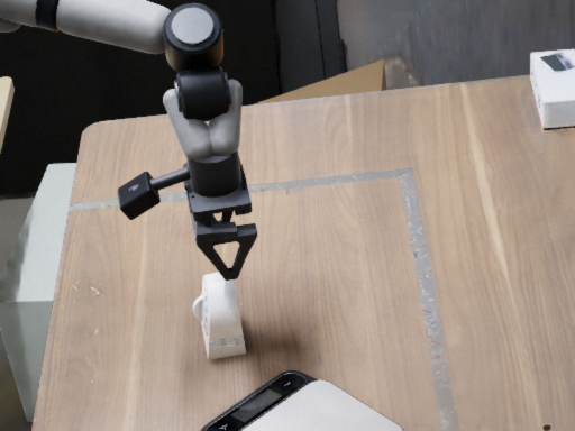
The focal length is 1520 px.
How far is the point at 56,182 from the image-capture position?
10.387 feet

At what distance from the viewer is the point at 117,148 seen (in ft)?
7.19

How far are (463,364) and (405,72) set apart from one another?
6.336 feet

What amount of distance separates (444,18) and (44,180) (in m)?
1.00

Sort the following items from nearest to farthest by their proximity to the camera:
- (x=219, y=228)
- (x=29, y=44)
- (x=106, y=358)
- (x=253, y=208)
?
(x=219, y=228) → (x=106, y=358) → (x=253, y=208) → (x=29, y=44)

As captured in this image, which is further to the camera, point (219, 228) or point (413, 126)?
point (413, 126)

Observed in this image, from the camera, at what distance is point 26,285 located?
2.89m

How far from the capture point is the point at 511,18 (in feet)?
11.54

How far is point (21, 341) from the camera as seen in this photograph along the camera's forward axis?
291.0 centimetres

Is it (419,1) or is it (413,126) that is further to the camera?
(419,1)

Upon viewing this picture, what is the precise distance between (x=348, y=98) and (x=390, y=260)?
1.320ft

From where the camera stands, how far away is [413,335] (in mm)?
1779

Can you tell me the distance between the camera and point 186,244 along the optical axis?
1980 millimetres

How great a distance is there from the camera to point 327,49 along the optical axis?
3.53 metres

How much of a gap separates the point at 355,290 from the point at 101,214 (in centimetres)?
39.9

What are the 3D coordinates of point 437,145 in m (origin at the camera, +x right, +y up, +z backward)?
(0.207, 0.097, -2.099)

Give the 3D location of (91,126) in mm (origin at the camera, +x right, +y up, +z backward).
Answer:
(-289, 132, -2251)
